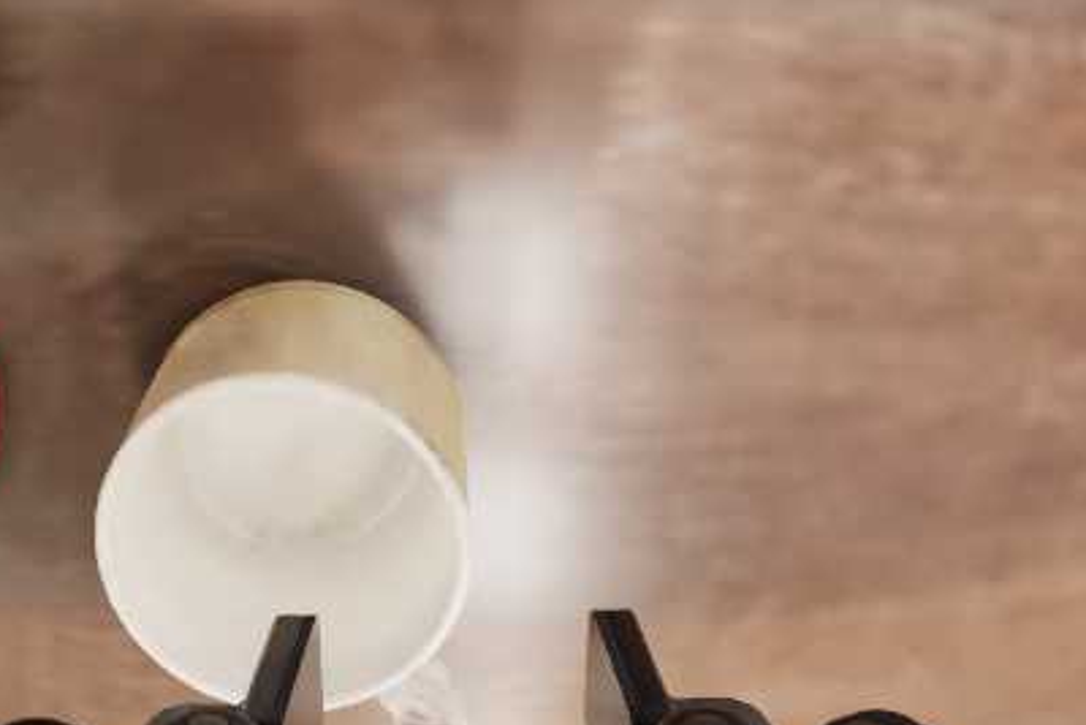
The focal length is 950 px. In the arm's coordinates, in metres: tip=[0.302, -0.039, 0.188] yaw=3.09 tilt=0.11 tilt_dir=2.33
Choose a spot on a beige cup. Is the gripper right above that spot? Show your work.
Beige cup: pixel (272, 465)
Spot straight below the gripper: (415, 433)
Offset right in the picture ≈ -0.041 m
Offset up in the picture ≈ -0.009 m
Picture right, in the arm's axes = (cos(yaw), sin(yaw)) = (cos(3.09), sin(3.09)) = (-0.999, 0.052)
Picture up, in the arm's axes = (-sin(yaw), cos(yaw)) = (-0.052, -0.999)
Move = offset right × picture right + offset up × picture up = -0.041 × (-0.999, 0.052) + (-0.009) × (-0.052, -0.999) = (0.041, 0.007) m
New position = tip + move = (0.302, -0.039) + (0.041, 0.007) = (0.343, -0.032) m
Length of the move = √(0.041² + 0.007²) = 0.042 m
Lined up (within 0.02 m)? 0.042 ≥ 0.02, so no
